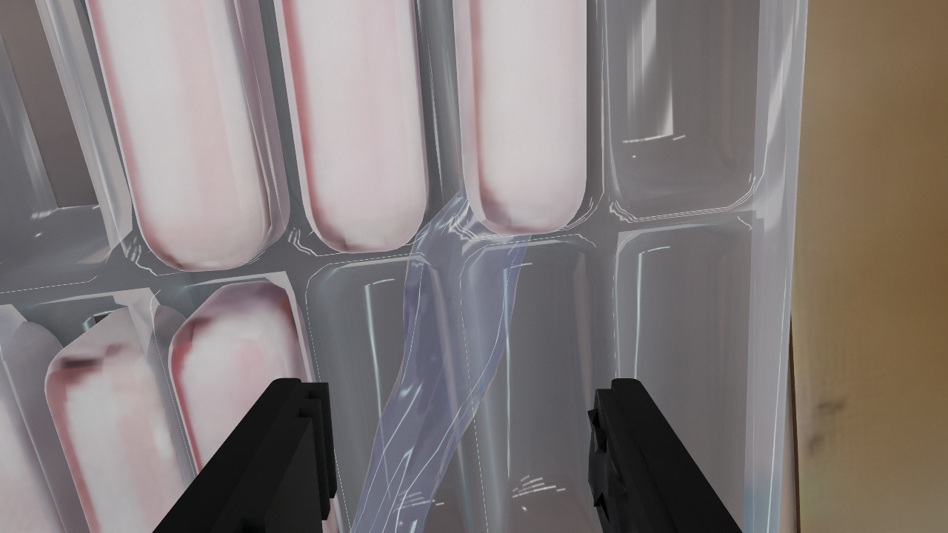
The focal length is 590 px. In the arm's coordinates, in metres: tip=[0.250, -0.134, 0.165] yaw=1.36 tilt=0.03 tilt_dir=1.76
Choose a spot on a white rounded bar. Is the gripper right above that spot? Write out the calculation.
White rounded bar: at (338, 111)
Spot straight below the gripper: (456, 262)
Offset right in the picture ~ -0.027 m
Offset up in the picture ~ 0.038 m
Picture right, in the arm's axes = (cos(yaw), sin(yaw)) = (cos(1.36), sin(1.36)) = (0.209, 0.978)
Picture up, in the arm's axes = (-sin(yaw), cos(yaw)) = (-0.978, 0.209)
Move = offset right * picture right + offset up * picture up = -0.027 * (0.209, 0.978) + 0.038 * (-0.978, 0.209) = (-0.043, -0.018) m
Target = tip + move = (0.250, -0.134) + (-0.043, -0.018) = (0.207, -0.152) m
Distance to move = sqrt((-0.043)**2 + (-0.018)**2) = 0.047 m
Lined up (within 0.02 m)? 0.047 >= 0.02, so no
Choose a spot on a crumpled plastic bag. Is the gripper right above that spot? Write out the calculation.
Crumpled plastic bag: at (398, 500)
Spot straight below the gripper: (456, 262)
Offset right in the picture ~ -0.017 m
Offset up in the picture ~ -0.071 m
Picture right, in the arm's axes = (cos(yaw), sin(yaw)) = (cos(1.36), sin(1.36)) = (0.209, 0.978)
Picture up, in the arm's axes = (-sin(yaw), cos(yaw)) = (-0.978, 0.209)
Move = offset right * picture right + offset up * picture up = -0.017 * (0.209, 0.978) + (-0.071) * (-0.978, 0.209) = (0.066, -0.031) m
Target = tip + move = (0.250, -0.134) + (0.066, -0.031) = (0.316, -0.165) m
Distance to move = sqrt(0.066**2 + (-0.031)**2) = 0.073 m
Lined up (within 0.02 m)? 0.073 >= 0.02, so no
